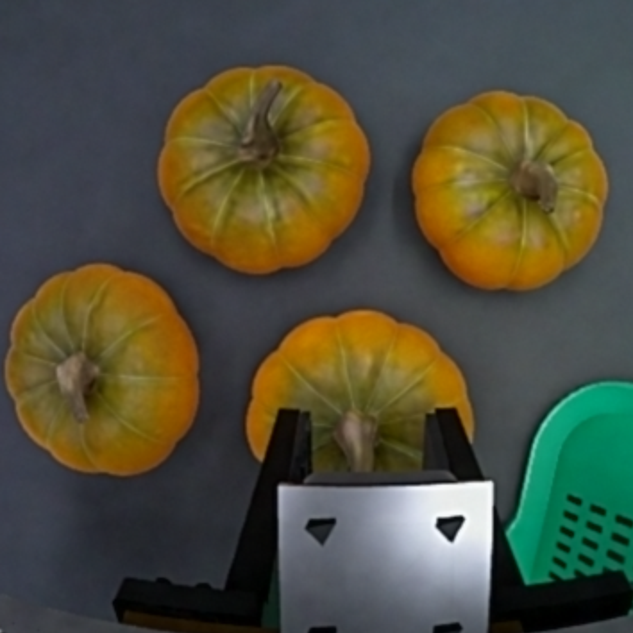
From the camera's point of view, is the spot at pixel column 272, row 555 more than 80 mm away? yep
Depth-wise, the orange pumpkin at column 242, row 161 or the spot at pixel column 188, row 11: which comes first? the orange pumpkin at column 242, row 161
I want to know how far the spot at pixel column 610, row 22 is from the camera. 239 mm
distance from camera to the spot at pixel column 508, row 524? 233 mm
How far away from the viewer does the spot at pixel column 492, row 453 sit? 239 mm
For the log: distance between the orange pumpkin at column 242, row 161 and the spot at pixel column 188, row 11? 112 mm
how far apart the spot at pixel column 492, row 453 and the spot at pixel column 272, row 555 149 mm
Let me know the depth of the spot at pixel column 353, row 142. 202 mm
